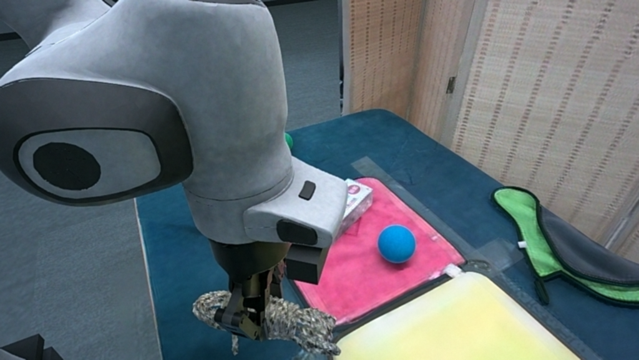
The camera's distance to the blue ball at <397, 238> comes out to 56 cm.
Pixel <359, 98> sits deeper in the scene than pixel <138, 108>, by 92 cm.
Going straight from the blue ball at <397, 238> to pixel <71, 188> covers 45 cm.
